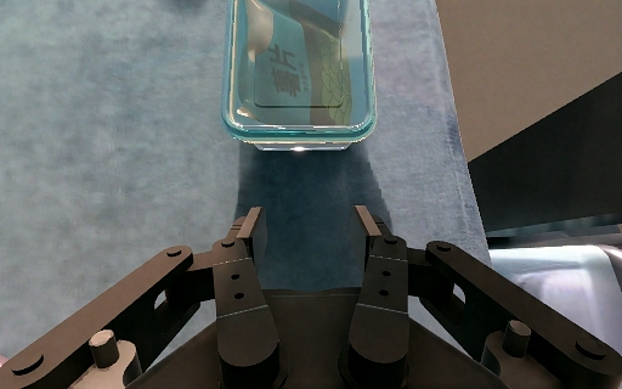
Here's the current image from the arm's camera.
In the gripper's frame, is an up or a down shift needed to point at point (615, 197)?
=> In the gripper frame, pointing straight at point (615, 197) requires the gripper to move down.
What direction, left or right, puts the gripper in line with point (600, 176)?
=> Right, as far as I can tell.
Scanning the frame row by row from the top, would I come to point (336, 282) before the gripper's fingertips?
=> No.
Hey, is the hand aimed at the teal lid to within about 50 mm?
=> no
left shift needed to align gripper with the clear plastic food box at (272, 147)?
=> yes
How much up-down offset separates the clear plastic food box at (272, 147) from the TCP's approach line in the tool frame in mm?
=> Nudge it 23 mm up.
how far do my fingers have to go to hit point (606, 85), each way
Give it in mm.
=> 323 mm right, 74 mm up and 188 mm forward, gripper frame.
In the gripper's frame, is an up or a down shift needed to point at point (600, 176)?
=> To aim directly at point (600, 176), the end effector must shift, in its own frame, down.
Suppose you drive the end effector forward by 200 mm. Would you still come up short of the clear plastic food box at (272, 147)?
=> no
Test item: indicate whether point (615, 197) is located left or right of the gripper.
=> Looks like right.
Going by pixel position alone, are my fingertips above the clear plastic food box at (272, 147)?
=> No.
